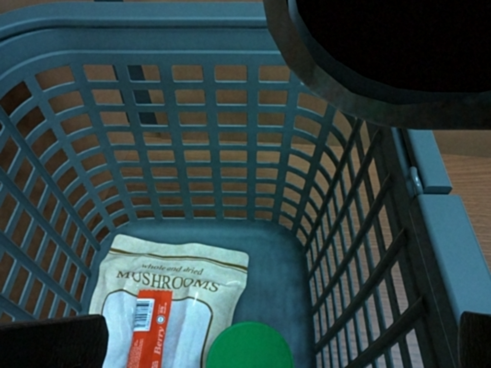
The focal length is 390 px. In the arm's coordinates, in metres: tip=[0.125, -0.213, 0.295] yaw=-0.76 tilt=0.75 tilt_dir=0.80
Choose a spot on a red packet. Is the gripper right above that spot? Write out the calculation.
Red packet: pixel (139, 355)
Spot straight below the gripper: below the picture
Offset right in the picture ~ -0.097 m
Offset up in the picture ~ 0.060 m
Picture right, in the arm's axes = (cos(yaw), sin(yaw)) = (cos(-0.76), sin(-0.76)) = (0.725, -0.689)
Picture up, in the arm's axes = (-sin(yaw), cos(yaw)) = (0.689, 0.725)
Move = offset right * picture right + offset up * picture up = -0.097 * (0.725, -0.689) + 0.060 * (0.689, 0.725) = (-0.029, 0.110) m
Target = tip + move = (0.125, -0.213) + (-0.029, 0.110) = (0.096, -0.103) m
Distance to move = sqrt((-0.029)**2 + 0.110**2) = 0.114 m
Lined up (within 0.02 m)? 0.114 >= 0.02, so no
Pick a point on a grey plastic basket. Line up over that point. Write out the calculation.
Grey plastic basket: pixel (446, 289)
Spot straight below the gripper: below the picture
Offset right in the picture ~ 0.073 m
Offset up in the picture ~ 0.034 m
Picture right, in the arm's axes = (cos(yaw), sin(yaw)) = (cos(-0.76), sin(-0.76)) = (0.725, -0.689)
Picture up, in the arm's axes = (-sin(yaw), cos(yaw)) = (0.689, 0.725)
Move = offset right * picture right + offset up * picture up = 0.073 * (0.725, -0.689) + 0.034 * (0.689, 0.725) = (0.076, -0.026) m
Target = tip + move = (0.125, -0.213) + (0.076, -0.026) = (0.201, -0.239) m
Distance to move = sqrt(0.076**2 + (-0.026)**2) = 0.080 m
Lined up before the move (within 0.02 m)? 0.080 >= 0.02, so no
